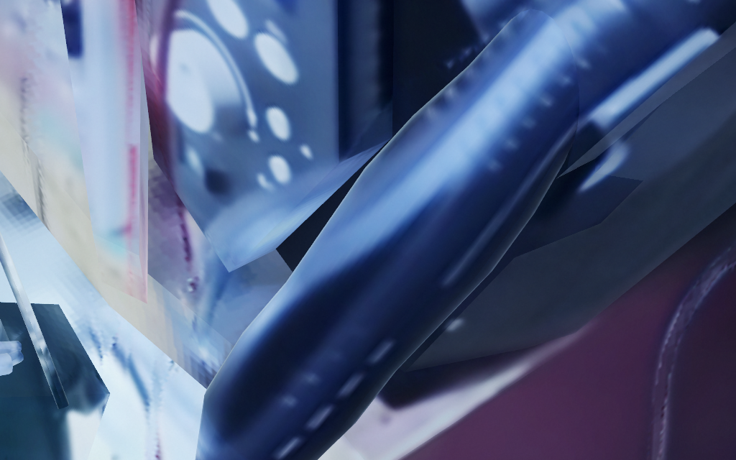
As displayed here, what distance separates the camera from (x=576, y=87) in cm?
51.2

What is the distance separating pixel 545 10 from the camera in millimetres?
510

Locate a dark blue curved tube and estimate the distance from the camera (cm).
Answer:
[417,196], 52.1 cm

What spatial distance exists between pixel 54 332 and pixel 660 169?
301 mm

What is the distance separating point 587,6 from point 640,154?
53 millimetres

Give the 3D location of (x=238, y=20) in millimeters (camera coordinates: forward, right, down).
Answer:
(596, -31, -50)

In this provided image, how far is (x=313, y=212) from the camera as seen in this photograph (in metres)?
0.641

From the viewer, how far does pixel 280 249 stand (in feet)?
2.192

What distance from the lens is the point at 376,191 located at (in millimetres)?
527

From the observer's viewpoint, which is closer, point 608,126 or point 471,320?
point 608,126

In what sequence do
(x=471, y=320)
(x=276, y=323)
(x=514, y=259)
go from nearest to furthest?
(x=276, y=323)
(x=514, y=259)
(x=471, y=320)

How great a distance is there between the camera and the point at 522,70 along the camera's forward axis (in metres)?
0.512

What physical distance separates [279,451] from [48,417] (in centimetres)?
23.3

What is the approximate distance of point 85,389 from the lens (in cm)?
78.9

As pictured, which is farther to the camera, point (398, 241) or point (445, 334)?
point (445, 334)

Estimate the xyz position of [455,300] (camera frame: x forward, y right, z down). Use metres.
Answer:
(0.535, 0.019, 0.015)

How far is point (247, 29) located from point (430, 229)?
0.096m

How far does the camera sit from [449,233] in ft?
1.712
